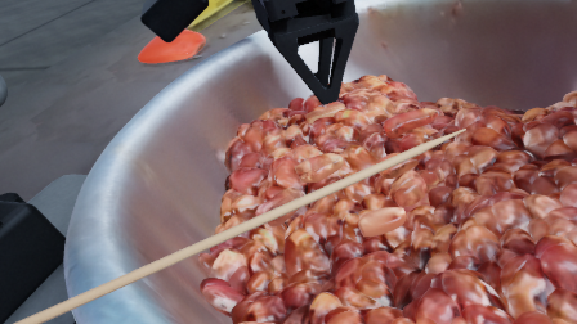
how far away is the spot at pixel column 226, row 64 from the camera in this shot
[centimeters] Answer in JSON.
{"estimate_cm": 40.8}
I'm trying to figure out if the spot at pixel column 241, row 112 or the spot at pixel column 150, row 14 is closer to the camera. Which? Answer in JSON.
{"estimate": "spot at pixel column 150, row 14"}
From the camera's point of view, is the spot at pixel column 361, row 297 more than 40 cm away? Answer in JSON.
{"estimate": false}
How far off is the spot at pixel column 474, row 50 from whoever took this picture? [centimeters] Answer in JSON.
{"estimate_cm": 43.0}
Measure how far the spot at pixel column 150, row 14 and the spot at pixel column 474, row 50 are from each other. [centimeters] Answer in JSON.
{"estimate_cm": 32.4}
